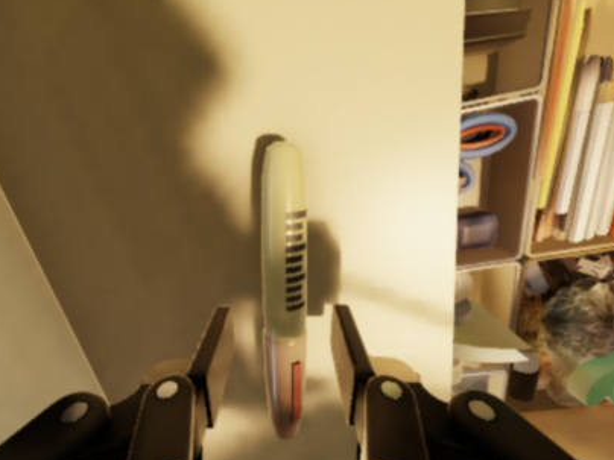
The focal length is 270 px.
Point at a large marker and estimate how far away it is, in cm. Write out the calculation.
Pixel: (284, 304)
Opposite edges: (284, 141), (284, 342)
Span in the image = 342 - 141 = 201 px
Real span ≈ 7.8 cm
Depth = focal length × real span / span in the image = 270 × 7.8 / 201 = 10.5 cm
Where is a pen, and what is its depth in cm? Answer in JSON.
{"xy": [569, 217], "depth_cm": 26.6}
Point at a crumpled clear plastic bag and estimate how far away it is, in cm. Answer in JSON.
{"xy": [591, 308], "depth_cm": 26.3}
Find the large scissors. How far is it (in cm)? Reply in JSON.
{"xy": [477, 125], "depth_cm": 24.7}
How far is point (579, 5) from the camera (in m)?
0.210
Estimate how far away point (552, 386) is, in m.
0.329
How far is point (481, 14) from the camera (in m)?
0.214
